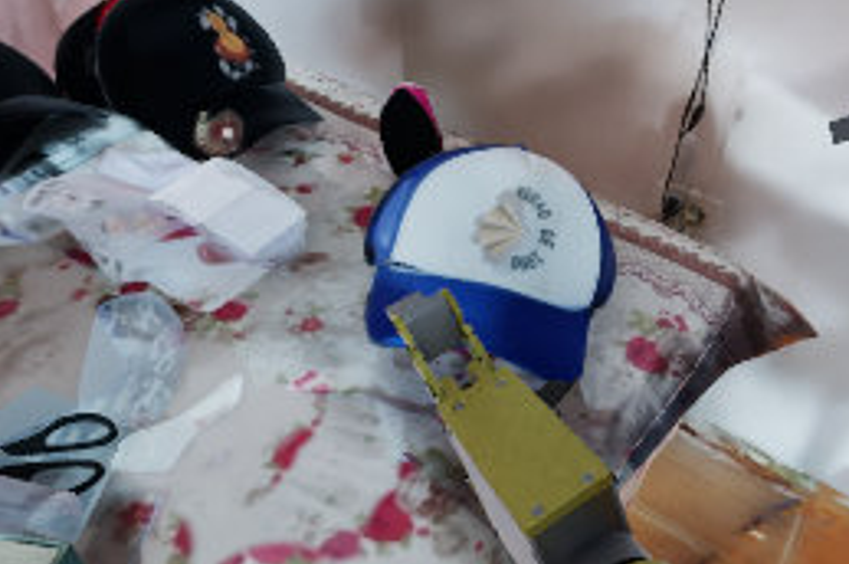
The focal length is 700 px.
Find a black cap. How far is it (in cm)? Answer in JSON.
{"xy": [185, 86], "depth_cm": 75.7}
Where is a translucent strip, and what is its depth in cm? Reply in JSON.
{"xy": [142, 450], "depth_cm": 49.1}
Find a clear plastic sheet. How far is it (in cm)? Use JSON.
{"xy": [132, 332], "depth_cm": 56.7}
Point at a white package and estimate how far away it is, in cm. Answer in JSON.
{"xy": [240, 204], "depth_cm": 65.3}
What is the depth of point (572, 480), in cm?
27.1
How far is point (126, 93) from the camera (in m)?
0.763
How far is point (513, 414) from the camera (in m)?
0.313
